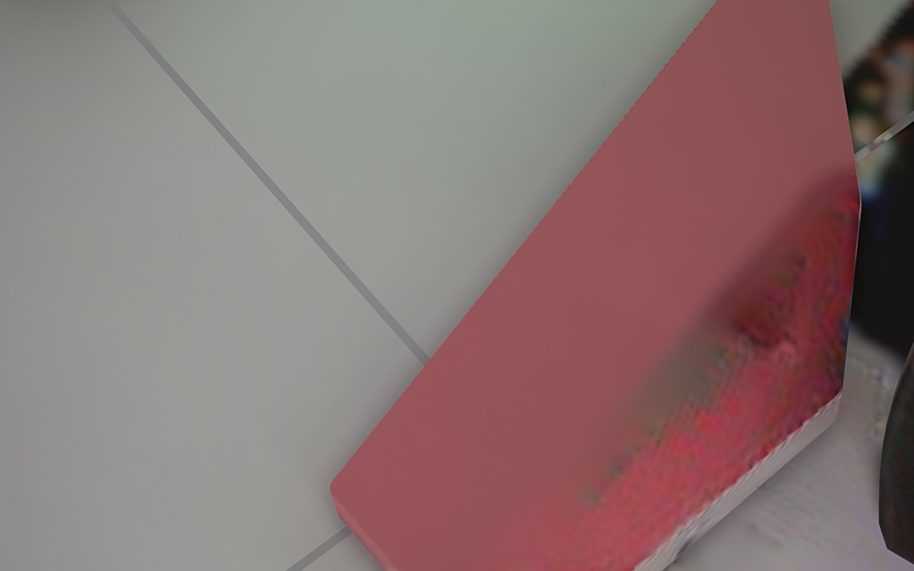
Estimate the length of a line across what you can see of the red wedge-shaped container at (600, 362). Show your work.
Physical size: about 12.7 cm
Edge pixels: (535, 227), (806, 445)
Apparent size = sqrt((806 - 535)^2 + (445 - 227)^2) = 348 px
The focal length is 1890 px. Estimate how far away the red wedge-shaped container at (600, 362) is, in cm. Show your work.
Distance = focal length * physical size / apparent size = 1890 * 12.7 / 348 = 69.0 cm
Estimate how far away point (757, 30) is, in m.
0.738
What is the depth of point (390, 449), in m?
0.661
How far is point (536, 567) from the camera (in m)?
0.634
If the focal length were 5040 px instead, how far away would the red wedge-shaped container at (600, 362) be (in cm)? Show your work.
Distance = focal length * physical size / apparent size = 5040 * 12.7 / 348 = 183.9 cm
